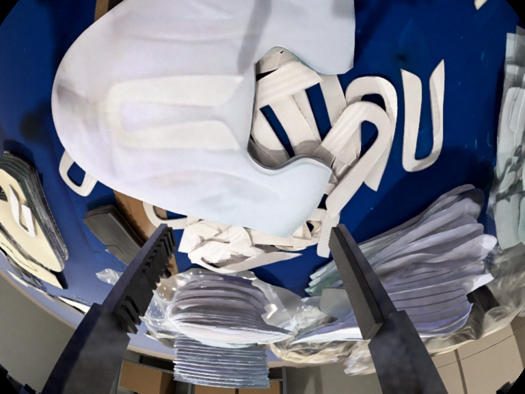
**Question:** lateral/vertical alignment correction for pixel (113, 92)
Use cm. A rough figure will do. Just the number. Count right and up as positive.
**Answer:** (-13, 8)

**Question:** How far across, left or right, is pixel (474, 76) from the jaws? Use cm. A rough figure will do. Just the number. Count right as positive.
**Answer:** 26

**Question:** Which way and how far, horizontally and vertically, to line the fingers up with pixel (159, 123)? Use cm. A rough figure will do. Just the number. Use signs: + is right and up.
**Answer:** (-8, 5)

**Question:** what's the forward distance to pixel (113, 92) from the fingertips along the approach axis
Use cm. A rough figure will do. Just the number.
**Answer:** 9

